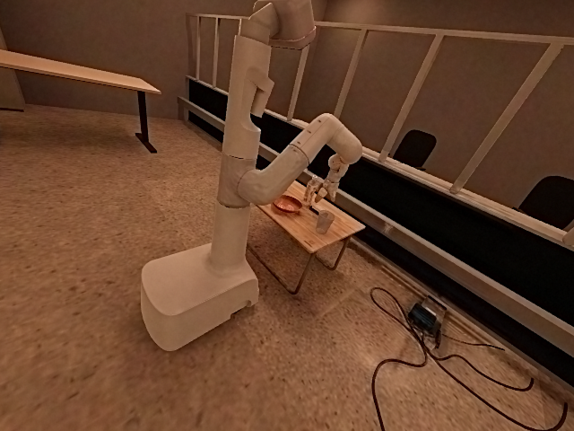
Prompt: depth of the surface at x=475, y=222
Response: 4.9 ft

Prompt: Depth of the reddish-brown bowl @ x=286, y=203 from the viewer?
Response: 4.9 ft

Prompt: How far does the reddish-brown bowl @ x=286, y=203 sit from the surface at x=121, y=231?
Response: 3.9 ft

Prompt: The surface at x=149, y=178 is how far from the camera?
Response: 7.4 ft

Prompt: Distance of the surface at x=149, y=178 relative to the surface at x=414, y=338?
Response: 8.8 ft

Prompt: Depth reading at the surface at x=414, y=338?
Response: 4.4 ft

